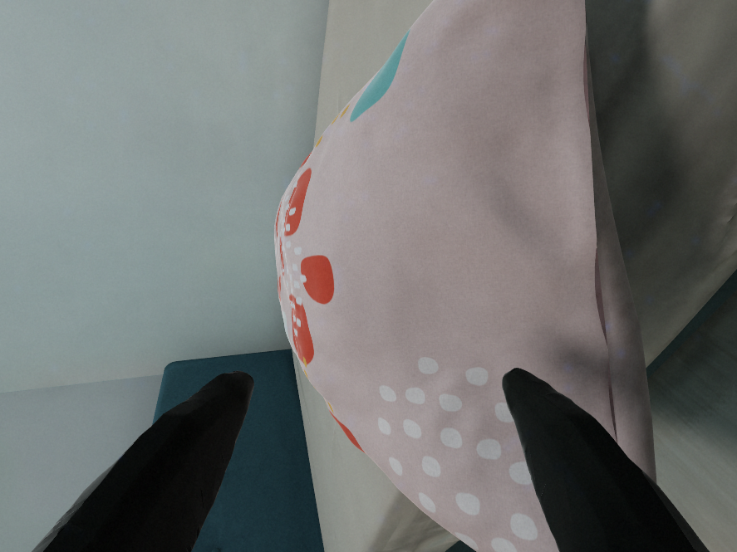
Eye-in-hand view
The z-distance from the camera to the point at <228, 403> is 9.0 cm.
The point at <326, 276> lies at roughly 24.7 cm from the camera.
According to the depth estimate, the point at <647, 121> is 19.7 cm from the camera.
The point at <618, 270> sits 17.2 cm from the camera.
